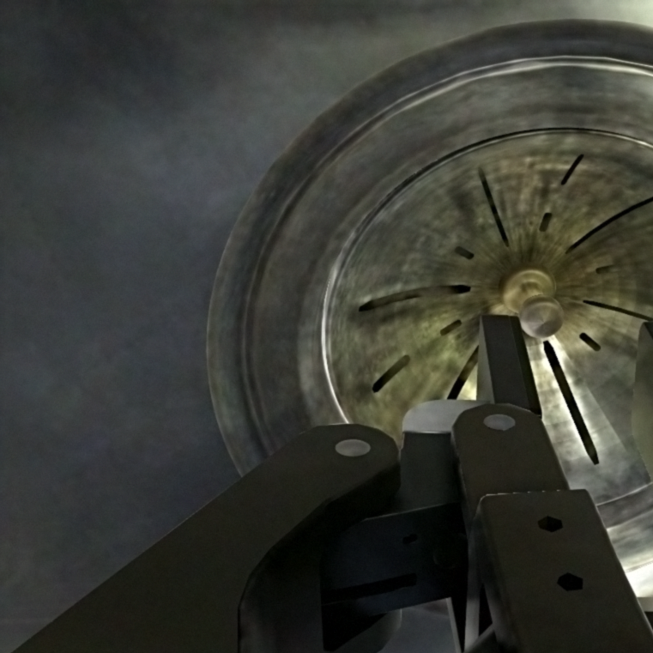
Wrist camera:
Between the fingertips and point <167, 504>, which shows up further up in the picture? The fingertips
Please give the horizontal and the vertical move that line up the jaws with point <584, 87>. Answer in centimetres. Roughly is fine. 0 centimetres to the right and 5 centimetres up
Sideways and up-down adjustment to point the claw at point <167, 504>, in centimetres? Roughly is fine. 8 centimetres to the left and 4 centimetres down
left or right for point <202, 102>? Left
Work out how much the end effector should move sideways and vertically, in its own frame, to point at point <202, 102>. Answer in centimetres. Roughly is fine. 6 centimetres to the left and 5 centimetres up
